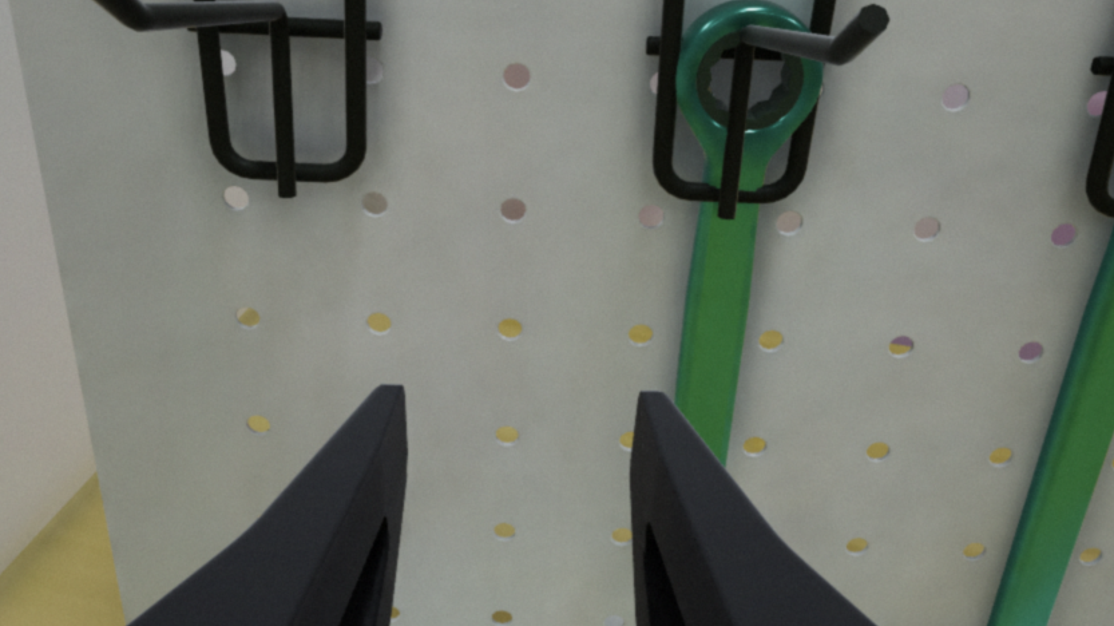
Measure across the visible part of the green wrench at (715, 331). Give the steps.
True size ≈ 1.2 cm
Edges: (682, 327), (744, 336)
Apparent size = √((744 − 682)² + (336 − 327)²) = 63 px
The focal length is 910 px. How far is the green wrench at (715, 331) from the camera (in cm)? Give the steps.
Depth = focal length × true size / apparent size = 910 × 1.2 / 63 = 17.3 cm
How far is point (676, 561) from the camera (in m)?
0.082
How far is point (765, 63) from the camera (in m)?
0.159
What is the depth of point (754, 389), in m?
0.185
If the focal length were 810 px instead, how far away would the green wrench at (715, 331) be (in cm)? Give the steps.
Depth = focal length × true size / apparent size = 810 × 1.2 / 63 = 15.4 cm
